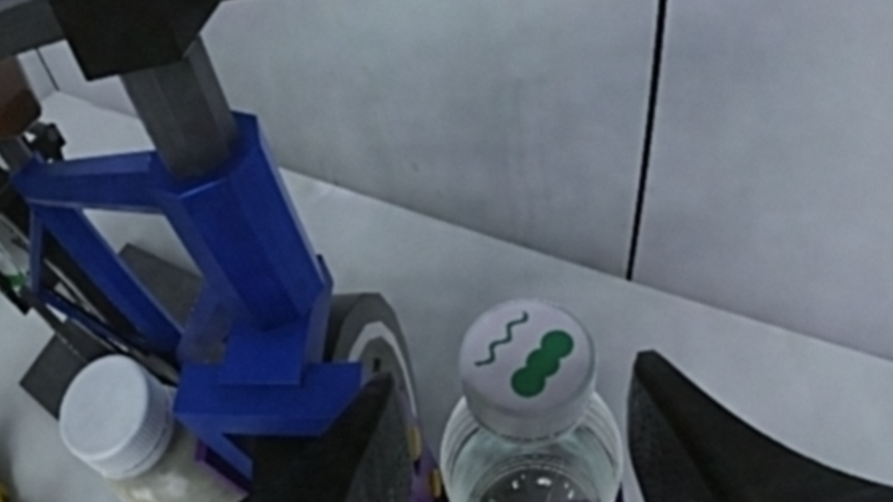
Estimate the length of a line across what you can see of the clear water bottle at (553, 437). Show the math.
True size: about 5.1 cm
Edges: (444, 437), (619, 437)
Apparent size = 619 - 444 = 175 px
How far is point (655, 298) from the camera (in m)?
0.401
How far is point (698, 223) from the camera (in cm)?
34.8
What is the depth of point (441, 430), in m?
0.344
